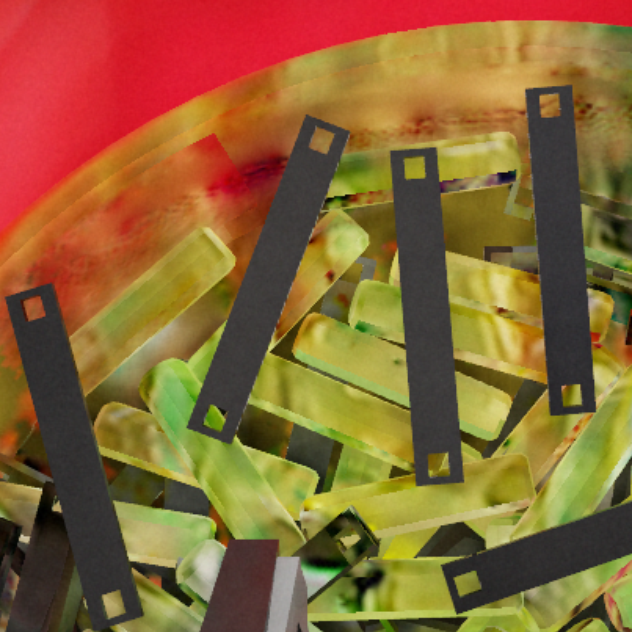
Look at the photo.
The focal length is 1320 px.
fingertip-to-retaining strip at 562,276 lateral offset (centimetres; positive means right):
0.9
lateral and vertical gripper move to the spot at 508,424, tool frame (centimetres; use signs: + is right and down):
(0.1, 5.0)
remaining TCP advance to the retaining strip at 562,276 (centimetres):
9.6
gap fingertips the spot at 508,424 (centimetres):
11.0
